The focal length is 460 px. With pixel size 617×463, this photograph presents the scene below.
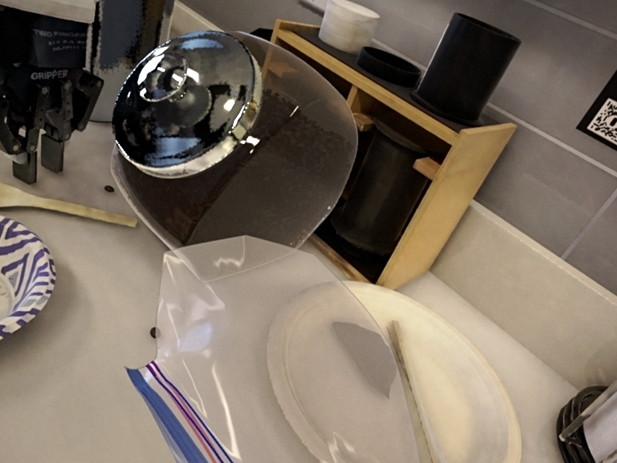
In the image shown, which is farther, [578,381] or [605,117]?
[578,381]

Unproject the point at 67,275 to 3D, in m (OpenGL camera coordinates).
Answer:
(-0.200, -0.037, -0.385)

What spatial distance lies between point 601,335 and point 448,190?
0.721 ft

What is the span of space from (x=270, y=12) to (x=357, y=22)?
24.5 cm

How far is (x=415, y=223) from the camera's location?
1.442 ft

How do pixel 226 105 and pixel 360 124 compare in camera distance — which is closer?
pixel 226 105

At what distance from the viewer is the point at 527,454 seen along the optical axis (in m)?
0.394

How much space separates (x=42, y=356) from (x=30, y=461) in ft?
0.244

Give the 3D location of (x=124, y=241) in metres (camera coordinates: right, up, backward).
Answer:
(-0.174, -0.009, -0.440)

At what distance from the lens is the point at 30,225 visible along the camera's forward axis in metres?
0.416

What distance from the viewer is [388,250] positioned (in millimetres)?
512

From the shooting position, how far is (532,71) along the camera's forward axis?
47.3 cm

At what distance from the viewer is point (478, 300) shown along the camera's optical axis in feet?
1.788

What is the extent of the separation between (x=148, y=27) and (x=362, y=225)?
1.163ft

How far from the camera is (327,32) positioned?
0.517 metres

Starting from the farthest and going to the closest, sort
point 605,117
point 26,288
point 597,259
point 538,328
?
1. point 538,328
2. point 597,259
3. point 605,117
4. point 26,288

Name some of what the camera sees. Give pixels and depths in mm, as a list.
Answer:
- clear zip bag (303,407): 294 mm
- black holder (448,73): 418 mm
- white round container (340,20): 503 mm
- shallow black ring (383,66): 465 mm
- paper towel holder (580,406): 430 mm

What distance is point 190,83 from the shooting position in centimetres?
35.7
